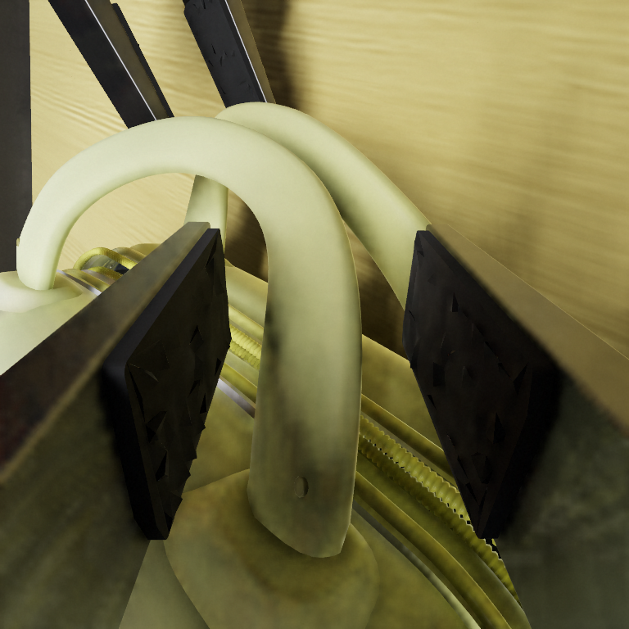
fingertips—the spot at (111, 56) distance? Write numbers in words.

Ten centimetres

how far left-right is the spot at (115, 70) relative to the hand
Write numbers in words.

Six centimetres to the left

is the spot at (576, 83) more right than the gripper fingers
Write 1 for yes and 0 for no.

1

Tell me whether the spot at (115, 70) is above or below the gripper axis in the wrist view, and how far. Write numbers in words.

Four centimetres up

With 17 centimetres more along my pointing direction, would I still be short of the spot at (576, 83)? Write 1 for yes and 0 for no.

0

